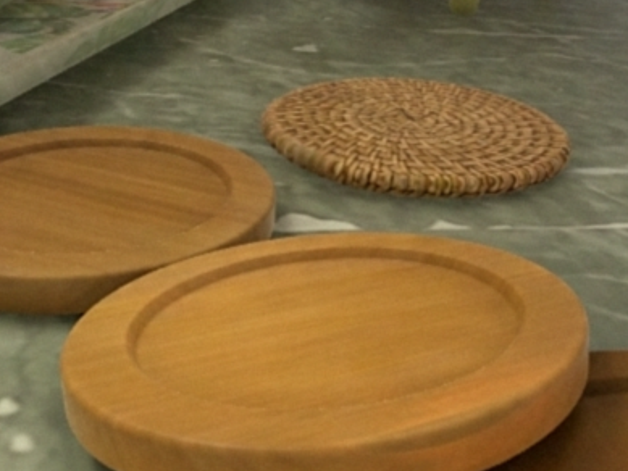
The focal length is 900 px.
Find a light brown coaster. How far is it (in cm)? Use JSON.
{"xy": [230, 420], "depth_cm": 12.5}
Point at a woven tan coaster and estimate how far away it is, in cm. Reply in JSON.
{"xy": [412, 139], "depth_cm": 28.0}
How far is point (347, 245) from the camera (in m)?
0.20
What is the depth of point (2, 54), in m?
0.33
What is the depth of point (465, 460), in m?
0.12
